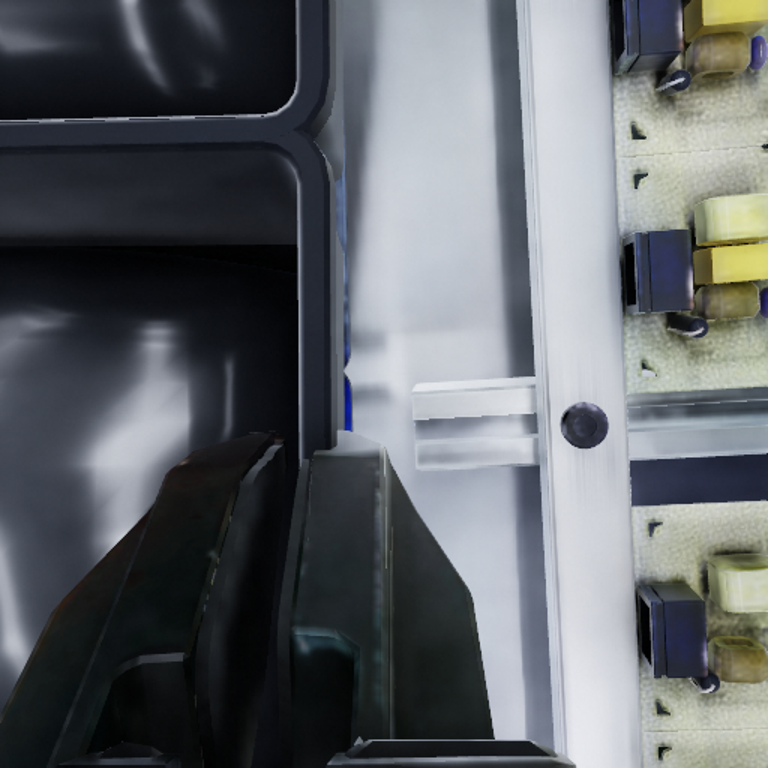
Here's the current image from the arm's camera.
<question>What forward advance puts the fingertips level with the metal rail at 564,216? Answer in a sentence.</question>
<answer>Only counting the approach direction, the metal rail at 564,216 is forward of the fingertip plane by 13 centimetres.</answer>
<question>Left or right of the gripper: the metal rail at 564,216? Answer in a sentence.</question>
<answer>To grasp the metal rail at 564,216, the jaws have to slide right.</answer>
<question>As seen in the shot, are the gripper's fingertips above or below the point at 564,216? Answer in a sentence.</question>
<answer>In the shot, the gripper's fingertips are below the point at 564,216.</answer>
